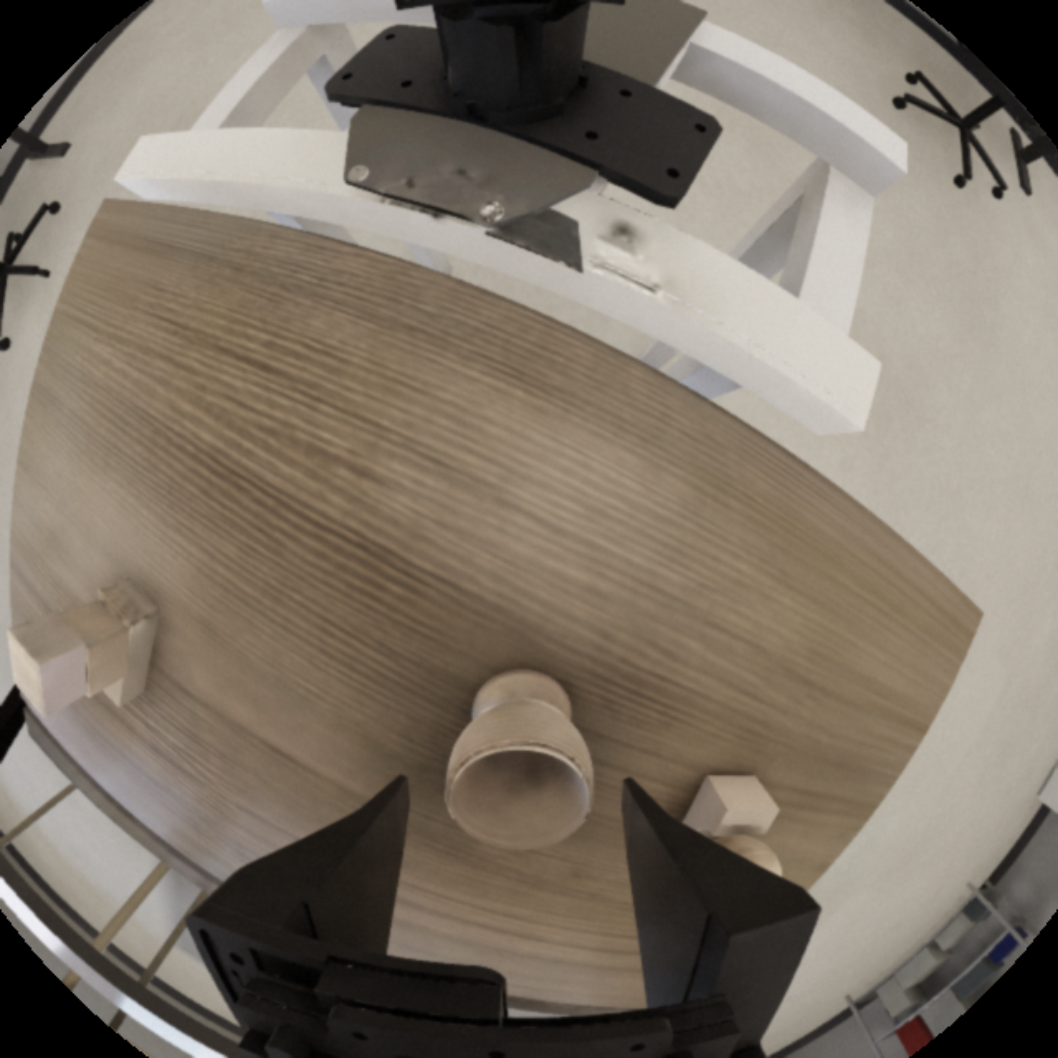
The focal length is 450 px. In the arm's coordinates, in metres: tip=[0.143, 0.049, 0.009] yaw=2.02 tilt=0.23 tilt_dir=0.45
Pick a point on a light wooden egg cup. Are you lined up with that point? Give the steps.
Light wooden egg cup: at (503, 767)
Where the gripper would land: (516, 768)
Offset right in the picture: about -0.005 m
Offset up in the picture: about 0.001 m
Picture right, in the arm's axes = (cos(yaw), sin(yaw)) = (cos(2.02), sin(2.02)) = (-0.434, 0.901)
Picture up, in the arm's axes = (-sin(yaw), cos(yaw)) = (-0.901, -0.434)
Move = offset right * picture right + offset up * picture up = -0.005 * (-0.434, 0.901) + 0.001 * (-0.901, -0.434) = (0.001, -0.005) m
New position = tip + move = (0.143, 0.049) + (0.001, -0.005) = (0.144, 0.044) m
Distance to move = sqrt(0.001^2 + (-0.005)^2) = 0.005 m
Lined up (within 0.02 m)? 0.005 < 0.02, so yes
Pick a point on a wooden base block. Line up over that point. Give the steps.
Wooden base block: at (126, 610)
Where the gripper would land: (516, 768)
Offset right in the picture: about -0.190 m
Offset up in the picture: about 0.044 m
Picture right, in the arm's axes = (cos(yaw), sin(yaw)) = (cos(2.02), sin(2.02)) = (-0.434, 0.901)
Picture up, in the arm's axes = (-sin(yaw), cos(yaw)) = (-0.901, -0.434)
Move = offset right * picture right + offset up * picture up = -0.190 * (-0.434, 0.901) + 0.044 * (-0.901, -0.434) = (0.043, -0.190) m
New position = tip + move = (0.143, 0.049) + (0.043, -0.190) = (0.186, -0.141) m
Distance to move = sqrt(0.043^2 + (-0.190)^2) = 0.195 m
Lined up before moving (within 0.02 m)? 0.195 >= 0.02, so no
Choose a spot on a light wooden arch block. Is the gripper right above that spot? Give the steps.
Light wooden arch block: at (738, 807)
Where the gripper would land: (516, 768)
Offset right in the picture: about 0.095 m
Offset up in the picture: about -0.038 m
Picture right, in the arm's axes = (cos(yaw), sin(yaw)) = (cos(2.02), sin(2.02)) = (-0.434, 0.901)
Picture up, in the arm's axes = (-sin(yaw), cos(yaw)) = (-0.901, -0.434)
Move = offset right * picture right + offset up * picture up = 0.095 * (-0.434, 0.901) + (-0.038) * (-0.901, -0.434) = (-0.007, 0.102) m
New position = tip + move = (0.143, 0.049) + (-0.007, 0.102) = (0.136, 0.151) m
Distance to move = sqrt((-0.007)^2 + 0.102^2) = 0.102 m
Lined up (within 0.02 m)? 0.102 >= 0.02, so no
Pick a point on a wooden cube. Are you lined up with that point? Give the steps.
Wooden cube: at (114, 643)
Where the gripper would land: (516, 768)
Offset right in the picture: about -0.184 m
Offset up in the picture: about 0.032 m
Picture right, in the arm's axes = (cos(yaw), sin(yaw)) = (cos(2.02), sin(2.02)) = (-0.434, 0.901)
Picture up, in the arm's axes = (-sin(yaw), cos(yaw)) = (-0.901, -0.434)
Move = offset right * picture right + offset up * picture up = -0.184 * (-0.434, 0.901) + 0.032 * (-0.901, -0.434) = (0.051, -0.180) m
New position = tip + move = (0.143, 0.049) + (0.051, -0.180) = (0.194, -0.131) m
Distance to move = sqrt(0.051^2 + (-0.180)^2) = 0.187 m
Lined up (within 0.02 m)? 0.187 >= 0.02, so no
